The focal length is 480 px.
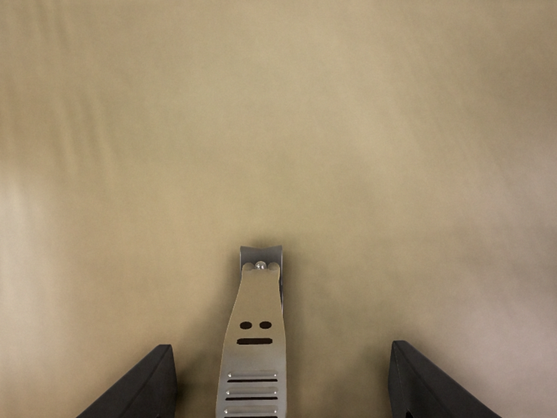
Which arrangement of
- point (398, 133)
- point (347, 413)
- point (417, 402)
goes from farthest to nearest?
1. point (398, 133)
2. point (347, 413)
3. point (417, 402)

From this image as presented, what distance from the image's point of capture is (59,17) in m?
0.146

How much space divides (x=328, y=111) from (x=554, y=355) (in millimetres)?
84

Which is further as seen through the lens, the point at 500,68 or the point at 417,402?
the point at 500,68

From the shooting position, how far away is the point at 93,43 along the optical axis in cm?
14.3

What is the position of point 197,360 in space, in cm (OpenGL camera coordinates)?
(-1.9, -3.6, -11.3)

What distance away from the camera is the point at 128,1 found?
14.8 cm

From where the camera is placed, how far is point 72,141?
0.132 metres

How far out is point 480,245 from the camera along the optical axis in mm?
122

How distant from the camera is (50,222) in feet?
0.409

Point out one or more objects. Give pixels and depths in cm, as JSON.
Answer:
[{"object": "silver nail clipper", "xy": [264, 356], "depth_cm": 7.5}]

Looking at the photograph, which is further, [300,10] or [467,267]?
[300,10]

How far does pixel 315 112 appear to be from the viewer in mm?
135

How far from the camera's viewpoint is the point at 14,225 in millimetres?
124

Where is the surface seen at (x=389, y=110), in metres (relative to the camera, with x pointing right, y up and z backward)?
(0.031, 0.028, -0.135)

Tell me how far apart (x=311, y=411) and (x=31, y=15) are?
13.9cm

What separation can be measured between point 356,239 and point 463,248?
2.7cm

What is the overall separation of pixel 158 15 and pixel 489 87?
0.331 feet
